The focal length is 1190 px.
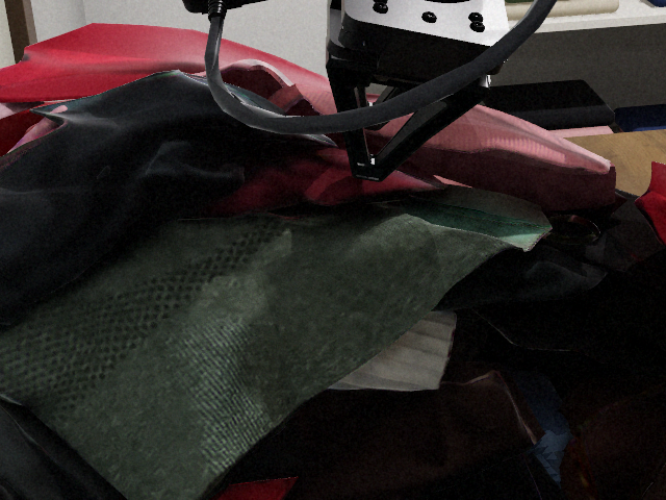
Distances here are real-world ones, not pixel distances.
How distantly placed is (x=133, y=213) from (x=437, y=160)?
0.590ft

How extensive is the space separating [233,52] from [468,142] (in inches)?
11.57

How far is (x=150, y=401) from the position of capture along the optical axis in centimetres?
52.2

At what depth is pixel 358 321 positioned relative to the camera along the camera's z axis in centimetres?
53.2

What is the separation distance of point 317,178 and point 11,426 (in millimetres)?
178

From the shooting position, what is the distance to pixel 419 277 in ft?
1.714

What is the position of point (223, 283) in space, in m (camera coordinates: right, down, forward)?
(-0.050, 0.015, 0.539)

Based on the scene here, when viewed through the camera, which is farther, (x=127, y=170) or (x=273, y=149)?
(x=273, y=149)

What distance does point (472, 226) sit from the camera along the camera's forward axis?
0.575 m

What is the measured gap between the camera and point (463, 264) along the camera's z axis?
515 millimetres

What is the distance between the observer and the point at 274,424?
529 mm

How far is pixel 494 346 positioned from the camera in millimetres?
667

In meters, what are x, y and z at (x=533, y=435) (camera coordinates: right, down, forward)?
(0.098, 0.091, 0.581)

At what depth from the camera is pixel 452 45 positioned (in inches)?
17.52

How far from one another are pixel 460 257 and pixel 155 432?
153 millimetres

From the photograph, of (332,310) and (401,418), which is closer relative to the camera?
(332,310)

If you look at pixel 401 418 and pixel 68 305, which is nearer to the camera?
pixel 68 305
